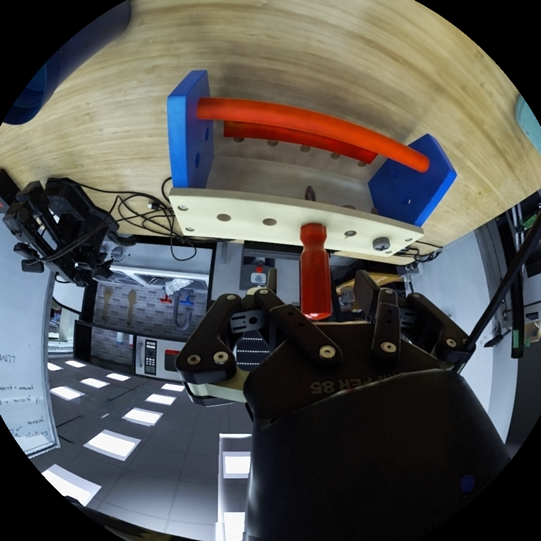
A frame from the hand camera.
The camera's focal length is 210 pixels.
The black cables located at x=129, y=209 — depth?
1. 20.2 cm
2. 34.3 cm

2. 34.3 cm

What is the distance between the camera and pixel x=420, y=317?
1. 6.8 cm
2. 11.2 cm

2. 11.2 cm

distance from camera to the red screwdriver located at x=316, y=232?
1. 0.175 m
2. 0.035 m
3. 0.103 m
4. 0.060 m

1. 0.175 m

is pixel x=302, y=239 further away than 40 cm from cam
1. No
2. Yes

1. No

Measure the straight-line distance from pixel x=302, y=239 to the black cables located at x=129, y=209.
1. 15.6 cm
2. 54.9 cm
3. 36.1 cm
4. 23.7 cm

3. 36.1 cm

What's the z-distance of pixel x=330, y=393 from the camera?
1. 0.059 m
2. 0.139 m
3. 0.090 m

1. 0.059 m

